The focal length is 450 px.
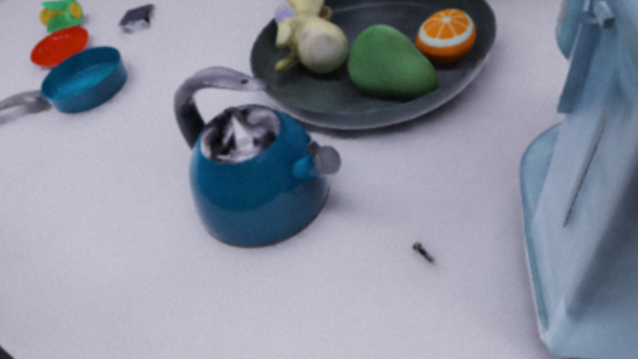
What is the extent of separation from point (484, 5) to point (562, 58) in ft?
0.294

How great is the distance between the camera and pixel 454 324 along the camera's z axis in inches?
12.11

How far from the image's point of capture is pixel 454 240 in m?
0.349

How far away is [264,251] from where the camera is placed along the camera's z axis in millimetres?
366

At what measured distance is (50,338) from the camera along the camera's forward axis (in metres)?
0.340

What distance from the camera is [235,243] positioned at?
36.6 cm

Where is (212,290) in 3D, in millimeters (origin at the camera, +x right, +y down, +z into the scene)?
(-87, 87, 349)

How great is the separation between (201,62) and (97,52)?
0.530 ft

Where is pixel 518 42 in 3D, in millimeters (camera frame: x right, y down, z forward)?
(196, -140, 491)

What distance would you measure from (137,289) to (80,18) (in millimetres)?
563

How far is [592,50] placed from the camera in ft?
0.625

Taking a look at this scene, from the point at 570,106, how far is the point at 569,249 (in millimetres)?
65

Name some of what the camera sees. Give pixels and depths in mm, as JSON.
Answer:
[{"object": "blue kettle", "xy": [250, 202], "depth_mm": 338}, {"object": "green toy food", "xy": [390, 60], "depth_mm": 422}]

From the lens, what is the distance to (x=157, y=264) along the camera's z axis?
1.223 ft

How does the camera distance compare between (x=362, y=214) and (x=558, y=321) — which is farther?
(x=362, y=214)

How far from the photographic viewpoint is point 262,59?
0.513m
